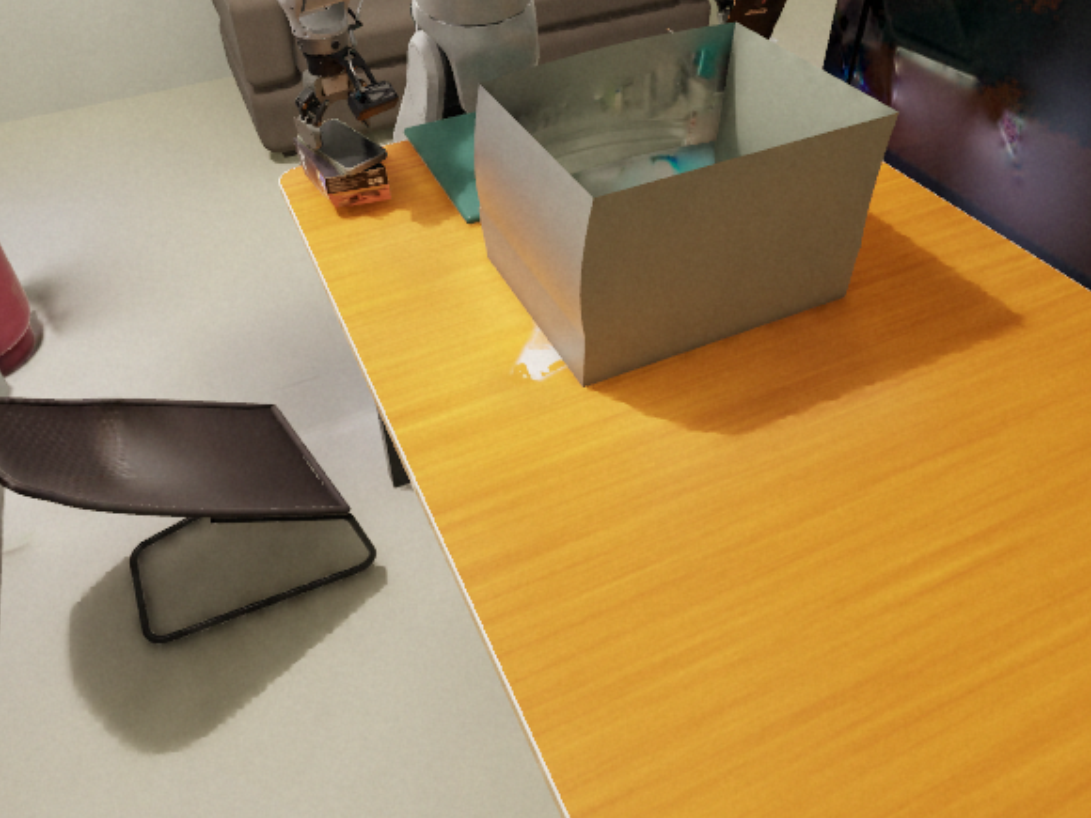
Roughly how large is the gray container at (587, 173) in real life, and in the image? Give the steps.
Physical size ~ 52.7 cm
Edge pixels: (487, 250), (898, 113)
Size in pixels = sqrt((898 - 487)**2 + (250 - 113)**2) = 433 px
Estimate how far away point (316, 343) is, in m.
2.268
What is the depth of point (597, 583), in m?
0.821
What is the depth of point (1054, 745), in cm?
68.8
